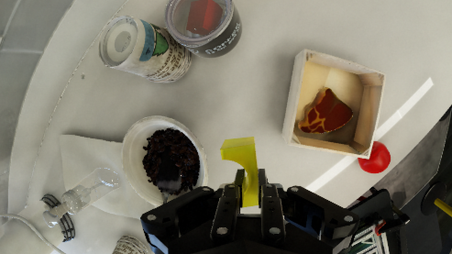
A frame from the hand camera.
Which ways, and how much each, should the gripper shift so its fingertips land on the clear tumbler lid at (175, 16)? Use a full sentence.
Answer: Getting the fingertips onto the clear tumbler lid at (175, 16) requires moving 87 millimeters left, 171 millimeters up and 42 millimeters forward.
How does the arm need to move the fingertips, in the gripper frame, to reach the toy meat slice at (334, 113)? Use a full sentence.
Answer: The fingertips will meet the toy meat slice at (334, 113) after a gripper-frame move of 130 millimeters right, 47 millimeters up and 131 millimeters forward.
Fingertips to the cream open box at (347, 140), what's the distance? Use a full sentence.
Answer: Measured from the fingertips, the cream open box at (347, 140) is 217 millimeters away.
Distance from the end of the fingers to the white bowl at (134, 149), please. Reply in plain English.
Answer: Distance from the fingertips to the white bowl at (134, 149): 230 millimeters.
